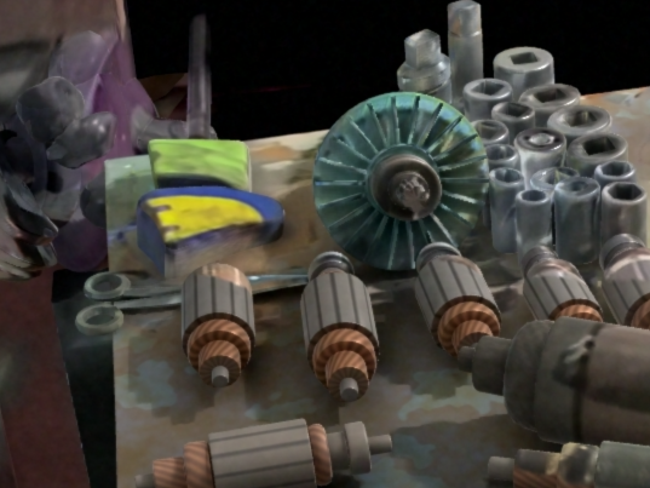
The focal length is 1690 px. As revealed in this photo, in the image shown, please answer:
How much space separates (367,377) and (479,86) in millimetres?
237

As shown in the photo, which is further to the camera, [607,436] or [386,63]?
[386,63]

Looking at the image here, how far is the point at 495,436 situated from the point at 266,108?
0.763 meters

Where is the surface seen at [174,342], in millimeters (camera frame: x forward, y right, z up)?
(768, -68, -44)

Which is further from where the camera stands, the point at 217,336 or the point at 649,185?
the point at 649,185

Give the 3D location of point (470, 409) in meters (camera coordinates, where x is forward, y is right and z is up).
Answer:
(0.703, 0.061, -0.069)

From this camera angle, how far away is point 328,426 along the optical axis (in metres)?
0.702

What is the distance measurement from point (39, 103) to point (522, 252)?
0.311m

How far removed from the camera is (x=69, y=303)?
103.1 centimetres

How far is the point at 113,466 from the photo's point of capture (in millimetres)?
1097

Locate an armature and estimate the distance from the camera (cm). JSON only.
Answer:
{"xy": [603, 402], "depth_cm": 63.9}

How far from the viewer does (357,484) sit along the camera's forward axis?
667 millimetres

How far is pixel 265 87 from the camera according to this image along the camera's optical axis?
57.11 inches

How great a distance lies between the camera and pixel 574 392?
644 millimetres

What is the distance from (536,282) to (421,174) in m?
0.077

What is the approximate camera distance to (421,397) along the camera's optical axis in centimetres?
71.4

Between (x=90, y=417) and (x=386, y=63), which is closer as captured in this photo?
(x=90, y=417)

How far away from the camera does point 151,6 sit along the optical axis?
1622 millimetres
